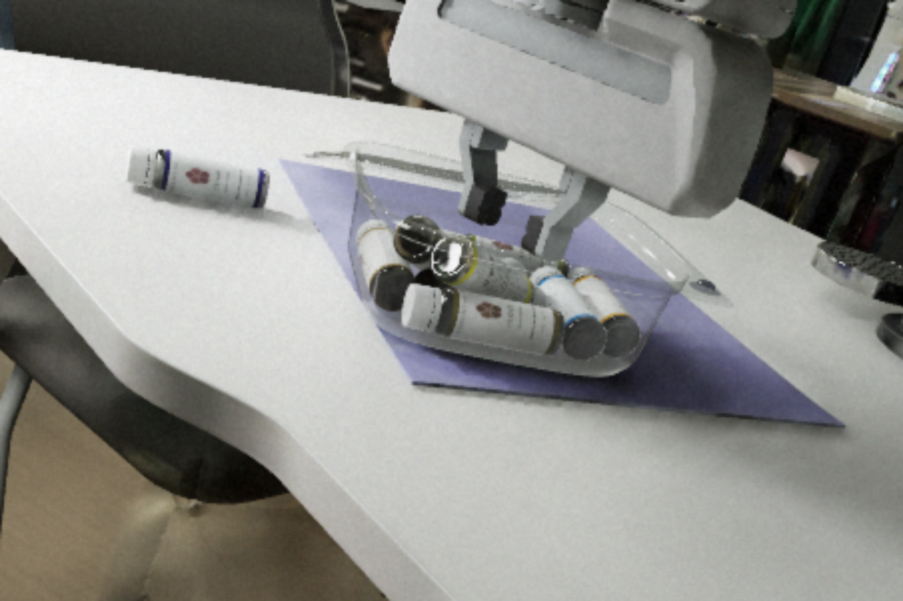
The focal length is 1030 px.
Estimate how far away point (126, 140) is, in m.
0.66
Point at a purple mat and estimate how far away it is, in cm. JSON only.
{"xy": [724, 380], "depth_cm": 57.5}
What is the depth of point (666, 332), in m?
0.62
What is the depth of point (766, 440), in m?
0.52
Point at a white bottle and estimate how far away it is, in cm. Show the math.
Pixel: (196, 176)
Opposite edges: (154, 168), (267, 190)
Size in pixels = √((267 − 154)² + (190 − 168)²) = 115 px
Real size ≈ 6.3 cm
Depth = focal length × real size ÷ size in pixels = 1030 × 6.3 ÷ 115 = 56.4 cm
